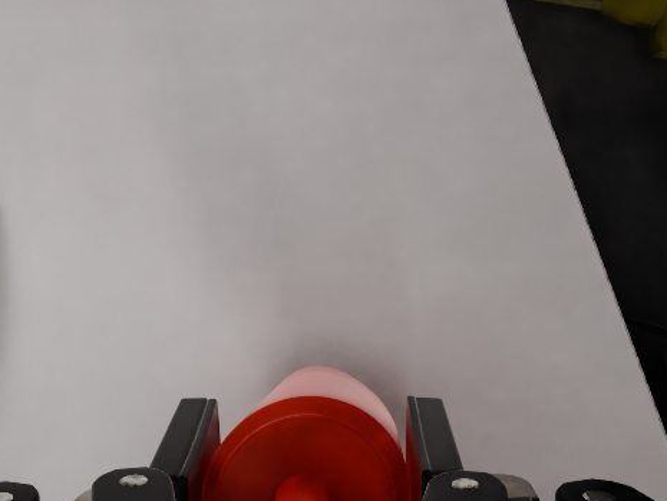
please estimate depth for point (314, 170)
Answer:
26.4 centimetres
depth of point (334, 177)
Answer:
26.4 centimetres
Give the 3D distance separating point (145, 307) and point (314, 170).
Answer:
5.5 centimetres
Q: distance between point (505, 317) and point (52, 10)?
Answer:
13.7 centimetres
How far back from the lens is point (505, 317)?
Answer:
26.4 centimetres
